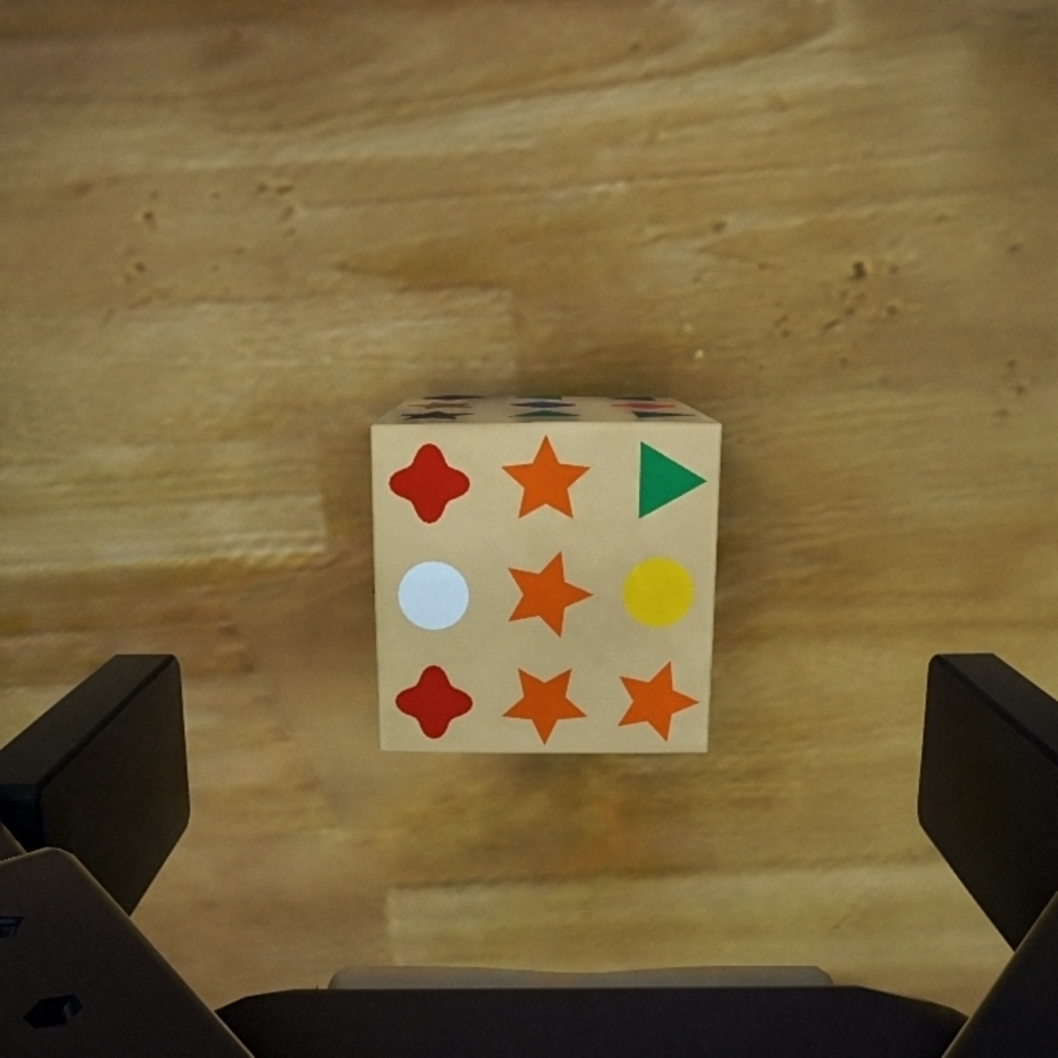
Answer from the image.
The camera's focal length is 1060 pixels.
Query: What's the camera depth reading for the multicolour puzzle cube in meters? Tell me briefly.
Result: In camera coordinates, the multicolour puzzle cube has a depth of 0.176 metres.
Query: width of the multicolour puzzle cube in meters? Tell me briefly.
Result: The breadth of the multicolour puzzle cube is about 0.056 metres.
